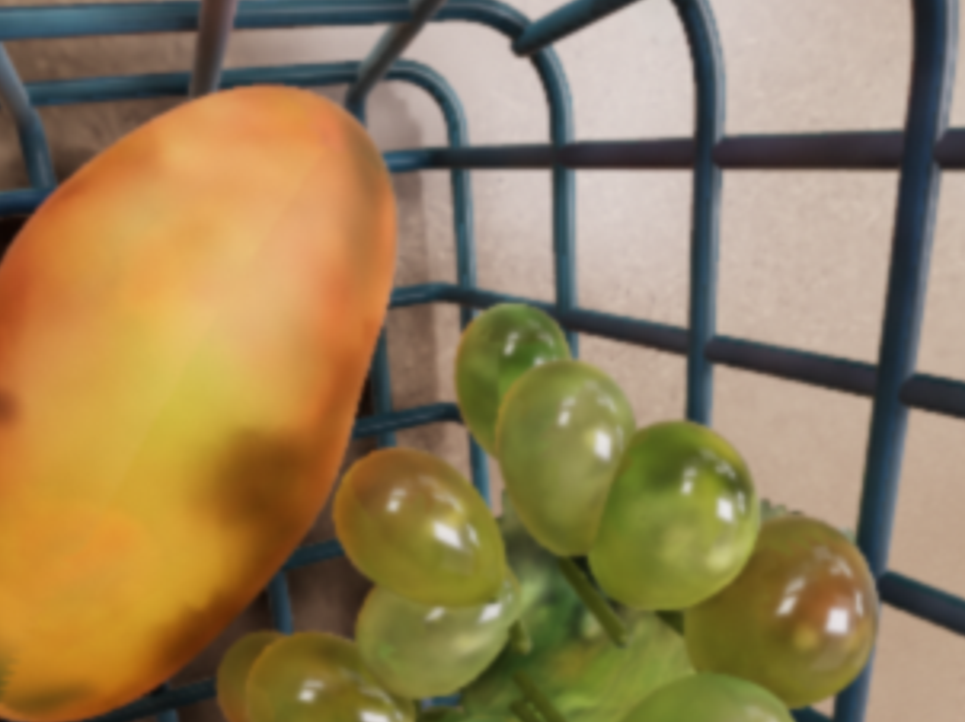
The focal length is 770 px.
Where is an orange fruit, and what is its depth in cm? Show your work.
Location: (119, 547)
Opposite edges: (63, 721), (247, 86)
Apparent size = sqrt((247 - 63)**2 + (721 - 86)**2) = 661 px
Actual size ~ 9.7 cm
Distance from the camera = focal length * actual size / apparent size = 770 * 9.7 / 661 = 11.3 cm
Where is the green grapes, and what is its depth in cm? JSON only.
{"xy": [717, 640], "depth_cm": 9.0}
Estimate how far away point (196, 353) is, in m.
0.101
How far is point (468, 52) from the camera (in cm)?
16.2
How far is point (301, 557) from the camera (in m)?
0.175
